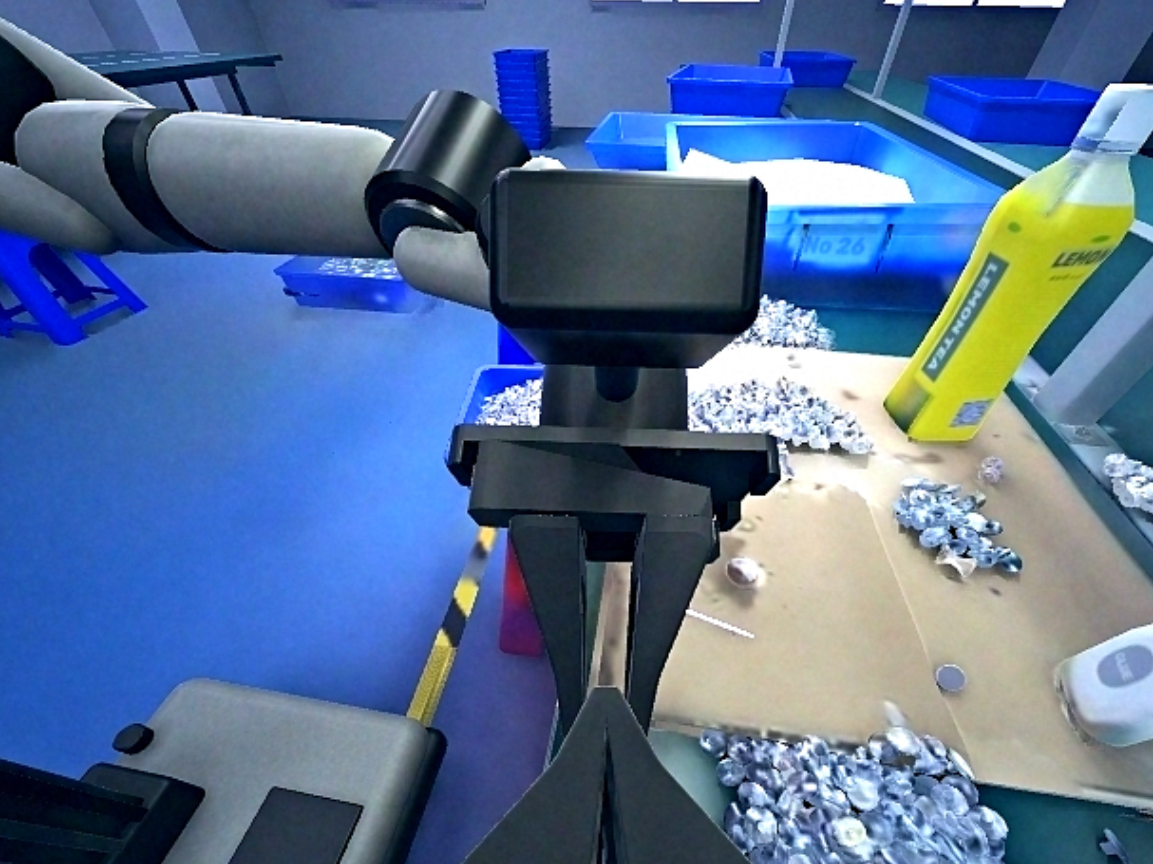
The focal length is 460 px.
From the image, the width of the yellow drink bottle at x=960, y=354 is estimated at 6.9 cm.
